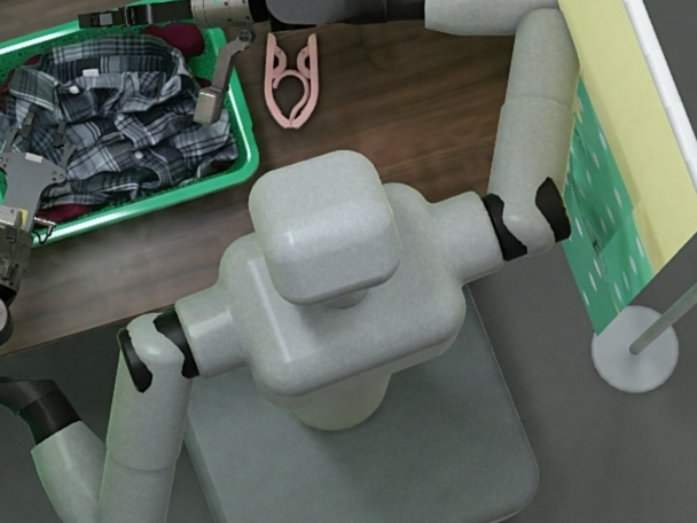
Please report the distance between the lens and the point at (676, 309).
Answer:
Approximately 407 cm.
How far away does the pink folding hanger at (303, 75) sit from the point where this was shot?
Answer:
Approximately 392 cm.
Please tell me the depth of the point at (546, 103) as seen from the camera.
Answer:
Approximately 345 cm.
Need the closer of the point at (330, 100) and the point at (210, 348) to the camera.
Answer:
The point at (210, 348).
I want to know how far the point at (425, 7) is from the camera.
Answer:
Approximately 354 cm.
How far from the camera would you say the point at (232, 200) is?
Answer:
Approximately 391 cm.
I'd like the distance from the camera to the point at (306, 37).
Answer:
Approximately 394 cm.
